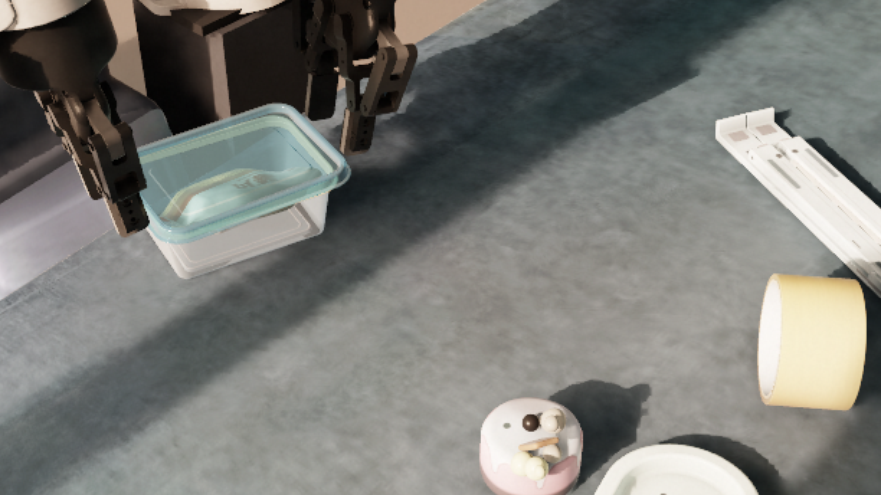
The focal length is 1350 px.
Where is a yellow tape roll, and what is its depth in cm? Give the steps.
Location: (824, 310)
Endpoints: (807, 406), (816, 276)
Span in pixels = √((816 − 807)² + (406 − 276)²) = 130 px
Actual span ≈ 8.7 cm
Depth = focal length × actual span / span in pixels = 1350 × 8.7 / 130 = 90.3 cm
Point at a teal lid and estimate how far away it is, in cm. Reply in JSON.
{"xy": [192, 170], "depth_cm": 96.1}
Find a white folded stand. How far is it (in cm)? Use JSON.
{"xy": [798, 183], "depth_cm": 109.9}
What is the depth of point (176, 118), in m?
1.418
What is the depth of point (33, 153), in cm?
120.0
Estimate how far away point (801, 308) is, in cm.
87.8
